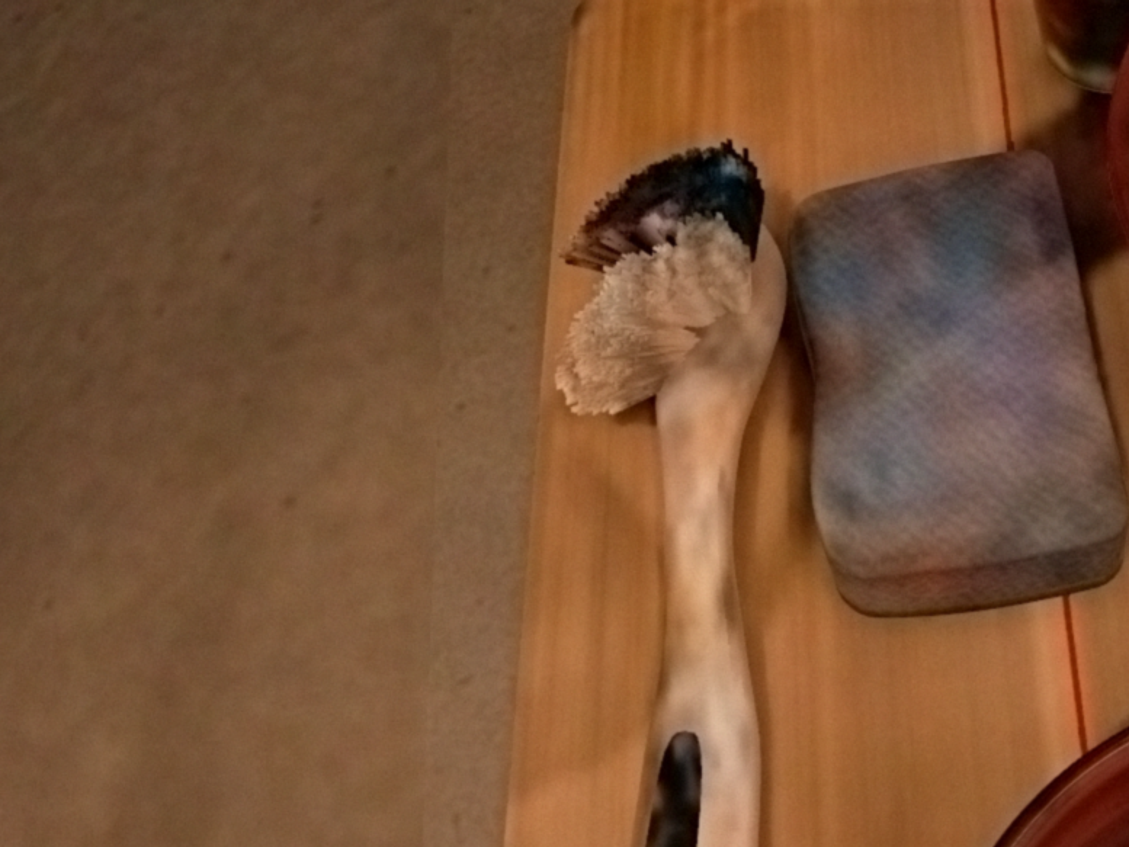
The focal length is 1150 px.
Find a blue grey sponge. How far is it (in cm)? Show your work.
Location: (985, 295)
Edges: (813, 416), (1095, 360)
Apparent span = √((1095 − 813)² + (416 − 360)²) = 288 px
Physical span ≈ 6.7 cm
Depth = focal length × physical span ÷ apparent span = 1150 × 6.7 ÷ 288 = 26.8 cm
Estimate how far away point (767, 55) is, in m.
0.368
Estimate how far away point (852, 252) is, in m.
0.296
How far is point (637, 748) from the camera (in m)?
0.288
